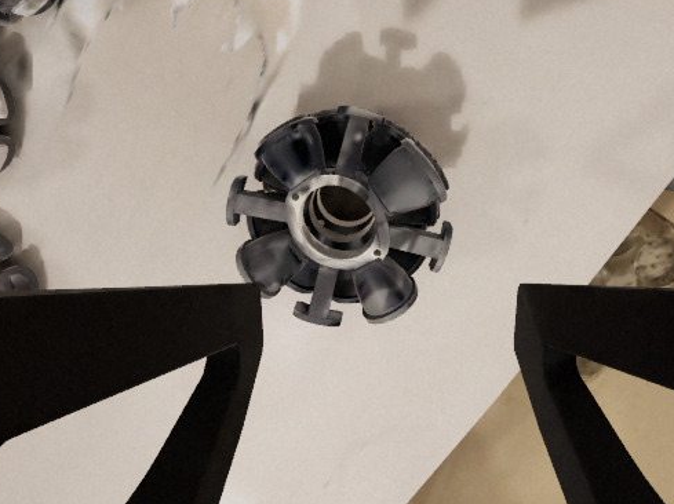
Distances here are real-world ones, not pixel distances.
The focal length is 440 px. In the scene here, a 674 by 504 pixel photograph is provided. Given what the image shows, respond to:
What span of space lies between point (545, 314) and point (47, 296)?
0.067m

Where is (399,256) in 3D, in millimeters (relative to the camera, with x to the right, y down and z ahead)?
(29, 1, 196)

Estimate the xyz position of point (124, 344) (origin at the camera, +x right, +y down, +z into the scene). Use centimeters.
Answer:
(-2.0, 0.9, 4.6)

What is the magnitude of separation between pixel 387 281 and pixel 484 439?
1.299 m

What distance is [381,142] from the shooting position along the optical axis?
0.181 metres

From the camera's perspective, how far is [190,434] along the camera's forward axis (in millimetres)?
70

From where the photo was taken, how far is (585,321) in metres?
0.058

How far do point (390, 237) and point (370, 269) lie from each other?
1.5 centimetres

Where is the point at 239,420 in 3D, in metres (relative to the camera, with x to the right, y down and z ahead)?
(-0.016, 0.027, 0.079)

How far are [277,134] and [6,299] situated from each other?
13.1 centimetres

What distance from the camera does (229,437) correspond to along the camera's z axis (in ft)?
0.246

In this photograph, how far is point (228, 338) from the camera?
72 millimetres

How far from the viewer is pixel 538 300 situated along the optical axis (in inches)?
2.91

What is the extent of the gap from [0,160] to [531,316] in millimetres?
267

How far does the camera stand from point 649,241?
33.06 inches

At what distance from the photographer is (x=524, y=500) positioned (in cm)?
134.6

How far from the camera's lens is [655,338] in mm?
44
